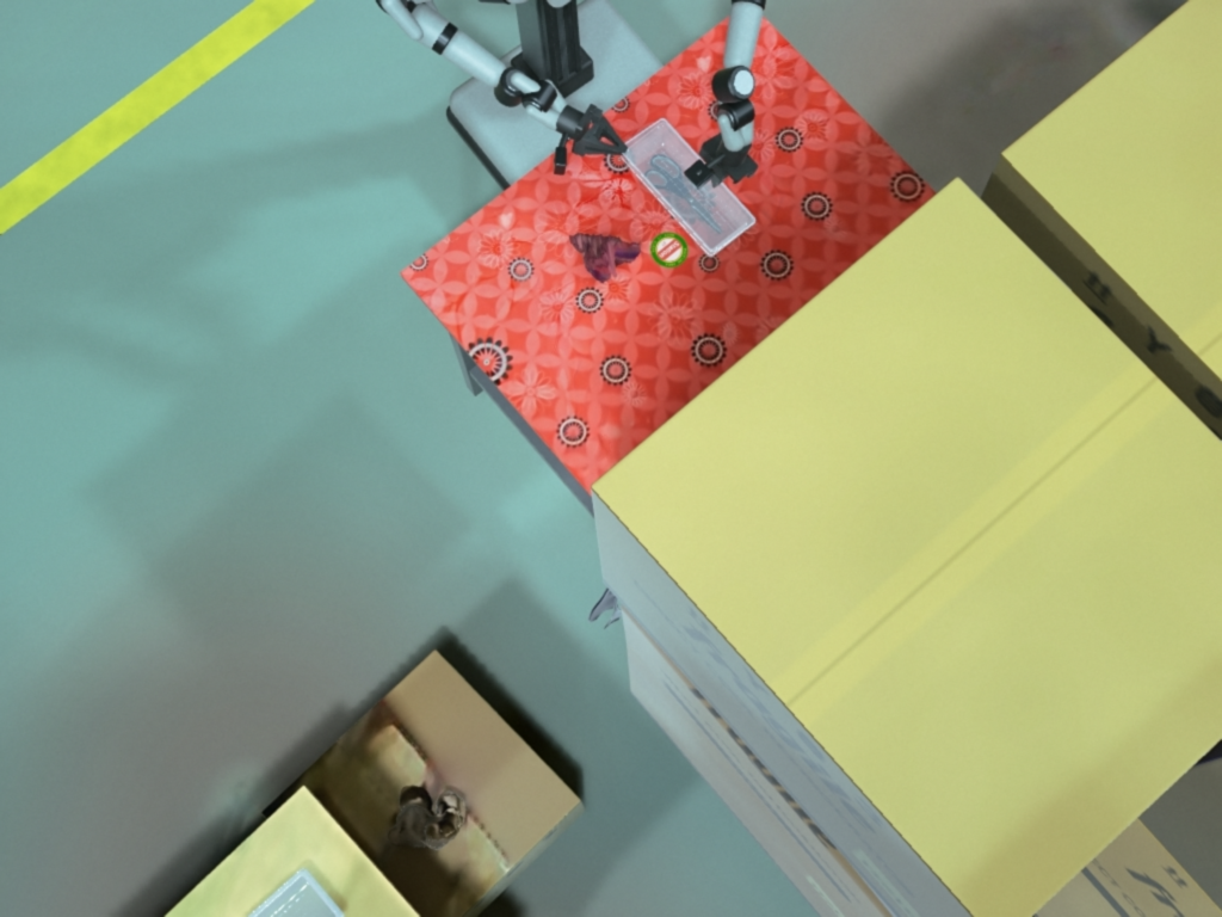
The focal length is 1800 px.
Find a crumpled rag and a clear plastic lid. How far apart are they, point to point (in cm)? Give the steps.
Crumpled rag: pixel (452, 808), depth ≈ 369.9 cm
Clear plastic lid: pixel (662, 160), depth ≈ 356.3 cm
Gap in the image plane ≈ 137.6 cm
Depth gap = 369.9 - 356.3 = 13.6 cm
Straight-line distance = sqrt(gap in the image plane^2 + depth gap^2) = sqrt(137.6^2 + 13.6^2) = 138.3 cm
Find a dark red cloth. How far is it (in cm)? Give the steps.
Location: (598, 258)
Edge pixels: (602, 282), (605, 236)
Apparent size = sqrt((605 - 602)^2 + (282 - 236)^2) = 46 px
True size ≈ 9.1 cm
Depth = focal length * true size / apparent size = 1800 * 9.1 / 46 = 356.1 cm
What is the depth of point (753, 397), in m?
2.17
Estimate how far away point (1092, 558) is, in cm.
210.7
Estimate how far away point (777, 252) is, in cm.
359.5
